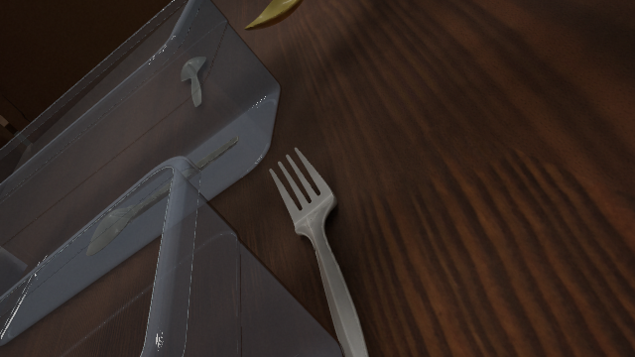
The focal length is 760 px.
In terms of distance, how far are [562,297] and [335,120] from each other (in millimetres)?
244

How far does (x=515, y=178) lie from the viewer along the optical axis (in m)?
0.298

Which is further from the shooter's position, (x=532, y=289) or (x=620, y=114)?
(x=620, y=114)

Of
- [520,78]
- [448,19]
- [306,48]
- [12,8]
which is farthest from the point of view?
[12,8]

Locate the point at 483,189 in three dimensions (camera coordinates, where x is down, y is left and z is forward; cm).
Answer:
(0.5, -6.7, 30.7)

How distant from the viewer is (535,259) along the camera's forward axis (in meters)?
0.258

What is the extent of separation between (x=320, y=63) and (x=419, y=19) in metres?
0.095

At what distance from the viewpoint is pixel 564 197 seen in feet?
0.888

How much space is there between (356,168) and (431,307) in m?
0.133

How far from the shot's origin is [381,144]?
0.398 m

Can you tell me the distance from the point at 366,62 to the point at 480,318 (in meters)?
0.269

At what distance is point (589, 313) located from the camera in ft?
0.742

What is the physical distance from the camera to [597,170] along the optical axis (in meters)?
0.269

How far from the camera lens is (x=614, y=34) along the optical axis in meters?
0.322

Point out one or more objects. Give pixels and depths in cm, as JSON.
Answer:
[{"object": "white fork", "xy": [313, 224], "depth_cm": 36.2}, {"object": "yellow spoon", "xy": [282, 8], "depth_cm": 42.9}]

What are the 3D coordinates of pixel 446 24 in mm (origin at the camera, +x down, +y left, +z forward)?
(-91, -76, 450)

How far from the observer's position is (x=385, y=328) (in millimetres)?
287

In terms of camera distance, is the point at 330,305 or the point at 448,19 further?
the point at 448,19
